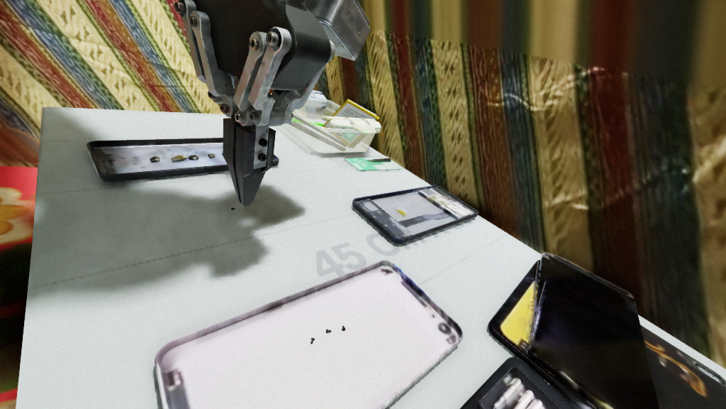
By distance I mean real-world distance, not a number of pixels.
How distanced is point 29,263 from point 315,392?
430 millimetres

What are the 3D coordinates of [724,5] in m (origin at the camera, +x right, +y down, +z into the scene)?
(0.260, -0.143, 0.205)

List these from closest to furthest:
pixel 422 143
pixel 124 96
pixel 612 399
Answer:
pixel 612 399
pixel 422 143
pixel 124 96

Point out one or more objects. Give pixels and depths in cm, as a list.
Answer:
- black screen (609, 361): 18.6 cm
- green soldering tip pack (361, 162): 40.6 cm

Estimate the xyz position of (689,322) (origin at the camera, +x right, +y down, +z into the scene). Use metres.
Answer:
(0.277, 0.100, 0.241)

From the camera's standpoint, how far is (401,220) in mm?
292

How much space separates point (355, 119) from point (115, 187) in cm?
27.3

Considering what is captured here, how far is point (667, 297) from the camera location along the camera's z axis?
9.80 inches

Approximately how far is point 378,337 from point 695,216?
0.276m

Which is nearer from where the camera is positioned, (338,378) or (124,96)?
(338,378)

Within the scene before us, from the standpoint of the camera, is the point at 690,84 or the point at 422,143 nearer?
the point at 690,84

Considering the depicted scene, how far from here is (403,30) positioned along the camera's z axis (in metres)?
0.404

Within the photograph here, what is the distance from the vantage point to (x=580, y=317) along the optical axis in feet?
0.712

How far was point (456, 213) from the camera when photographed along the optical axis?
32.9 centimetres

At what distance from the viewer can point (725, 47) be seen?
207mm

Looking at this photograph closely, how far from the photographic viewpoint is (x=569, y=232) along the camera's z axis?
295mm

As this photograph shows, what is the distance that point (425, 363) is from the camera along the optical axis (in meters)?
0.161

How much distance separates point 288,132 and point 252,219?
9.57 inches
